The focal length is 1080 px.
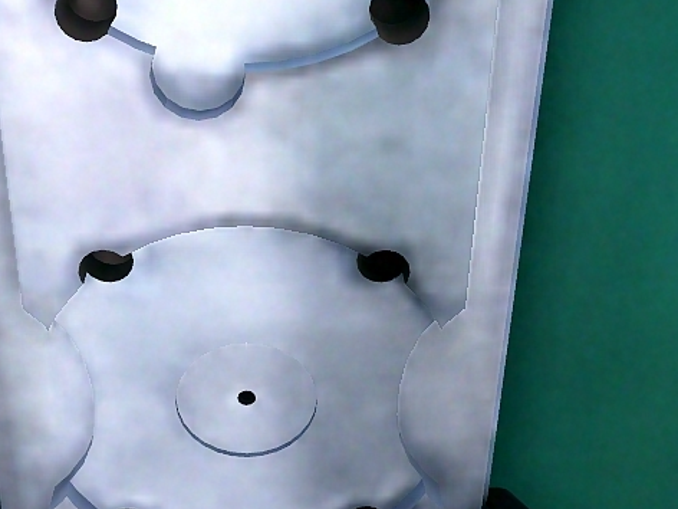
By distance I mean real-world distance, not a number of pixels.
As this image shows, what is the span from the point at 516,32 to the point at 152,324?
0.038m

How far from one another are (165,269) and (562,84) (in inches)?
1.57

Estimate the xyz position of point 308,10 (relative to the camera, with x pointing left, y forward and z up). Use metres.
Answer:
(0.002, 0.079, 0.018)

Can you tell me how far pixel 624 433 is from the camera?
120 mm

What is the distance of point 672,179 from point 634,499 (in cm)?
4.1

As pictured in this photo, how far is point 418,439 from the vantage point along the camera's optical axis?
101mm

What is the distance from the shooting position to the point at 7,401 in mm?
97

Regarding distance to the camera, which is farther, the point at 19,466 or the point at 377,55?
the point at 19,466

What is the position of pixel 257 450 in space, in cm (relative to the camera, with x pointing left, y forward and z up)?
(0.7, 10.0, -1.8)

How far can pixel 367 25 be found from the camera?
8.0 centimetres

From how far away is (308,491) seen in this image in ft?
0.333

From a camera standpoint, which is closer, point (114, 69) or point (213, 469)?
point (114, 69)

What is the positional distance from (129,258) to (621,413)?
58 millimetres

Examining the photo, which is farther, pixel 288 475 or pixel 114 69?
pixel 288 475

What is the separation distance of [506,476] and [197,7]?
6.8cm

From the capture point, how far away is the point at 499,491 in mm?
108

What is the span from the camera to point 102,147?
81mm

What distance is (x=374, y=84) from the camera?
80 mm

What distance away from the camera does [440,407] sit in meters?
0.100

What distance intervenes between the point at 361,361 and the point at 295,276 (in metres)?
0.010

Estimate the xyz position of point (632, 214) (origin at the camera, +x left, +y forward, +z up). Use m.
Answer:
(-0.029, 0.106, 0.004)
